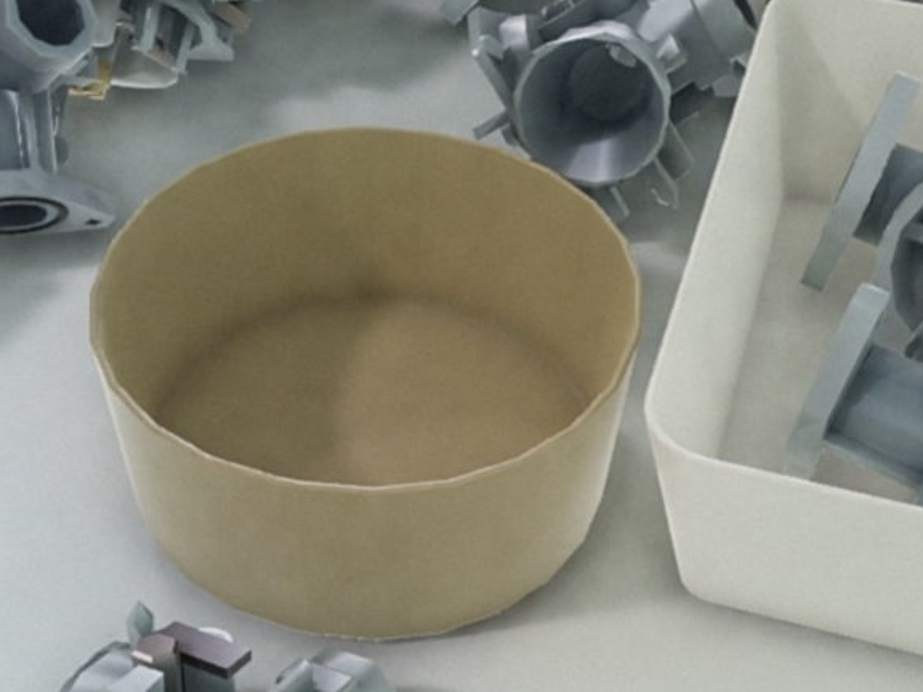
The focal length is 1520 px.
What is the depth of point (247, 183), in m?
0.35
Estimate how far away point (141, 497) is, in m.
0.32
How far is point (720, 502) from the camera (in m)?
0.28
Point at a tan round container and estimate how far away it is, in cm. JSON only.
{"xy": [294, 362], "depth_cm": 36.4}
